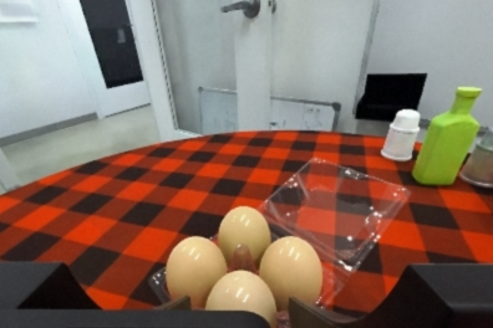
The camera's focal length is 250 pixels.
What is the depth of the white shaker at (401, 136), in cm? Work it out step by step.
Physical span ≈ 7.6 cm
Edge pixels: (394, 159), (411, 109)
Span in pixels = sqrt((411 - 394)^2 + (159 - 109)^2) = 53 px
Distance from the camera = focal length * physical span / span in pixels = 250 * 7.6 / 53 = 35.8 cm
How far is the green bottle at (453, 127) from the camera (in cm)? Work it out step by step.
Physical span ≈ 12.0 cm
Edge pixels: (430, 184), (470, 87)
Span in pixels = sqrt((470 - 430)^2 + (184 - 87)^2) = 105 px
Distance from the camera = focal length * physical span / span in pixels = 250 * 12.0 / 105 = 28.6 cm
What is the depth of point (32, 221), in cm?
30.2
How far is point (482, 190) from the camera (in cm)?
31.3
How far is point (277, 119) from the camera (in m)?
1.365
